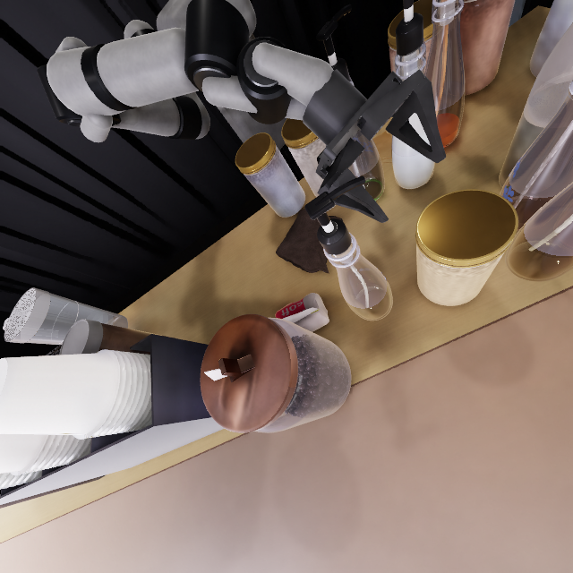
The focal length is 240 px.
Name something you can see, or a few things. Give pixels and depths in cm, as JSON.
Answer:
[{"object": "stacked cups", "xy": [81, 391], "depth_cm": 23.3}, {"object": "brown jar lid", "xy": [231, 373], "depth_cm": 23.7}]

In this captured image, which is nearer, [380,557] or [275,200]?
[380,557]

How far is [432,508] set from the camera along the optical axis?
1.040 ft

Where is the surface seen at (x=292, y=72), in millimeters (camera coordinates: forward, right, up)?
(229, 6, 204)

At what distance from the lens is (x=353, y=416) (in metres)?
0.395

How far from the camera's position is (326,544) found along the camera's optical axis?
0.355 meters

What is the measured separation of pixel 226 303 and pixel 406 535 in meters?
0.511

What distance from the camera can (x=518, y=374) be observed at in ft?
1.057

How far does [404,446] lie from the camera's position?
0.352 meters

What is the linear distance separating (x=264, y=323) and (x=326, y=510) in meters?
0.331

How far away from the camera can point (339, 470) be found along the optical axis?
0.379 meters

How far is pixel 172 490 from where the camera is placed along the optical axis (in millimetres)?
502

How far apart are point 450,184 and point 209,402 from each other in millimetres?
537

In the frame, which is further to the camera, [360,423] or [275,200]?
[275,200]

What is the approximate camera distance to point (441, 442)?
0.335 meters

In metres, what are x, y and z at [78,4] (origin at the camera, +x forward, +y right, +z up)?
(1.118, -0.965, 1.309)

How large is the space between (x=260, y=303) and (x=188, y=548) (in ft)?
1.561
